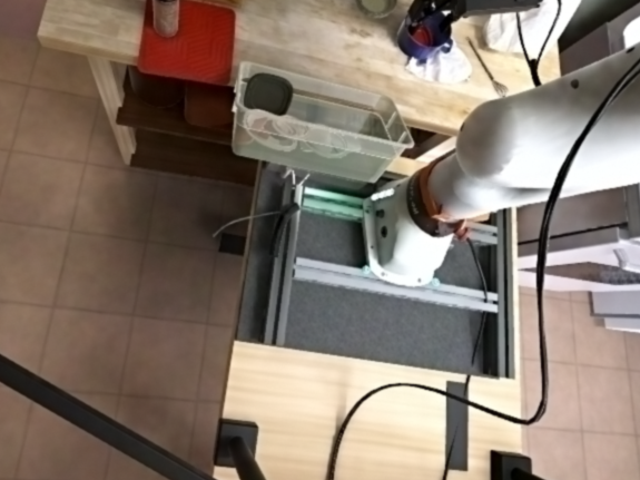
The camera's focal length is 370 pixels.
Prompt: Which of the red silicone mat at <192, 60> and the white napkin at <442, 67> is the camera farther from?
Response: The white napkin.

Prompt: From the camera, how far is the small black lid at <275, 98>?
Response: 780 millimetres.

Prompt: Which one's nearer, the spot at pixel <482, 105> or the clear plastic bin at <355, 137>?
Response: The spot at pixel <482, 105>.

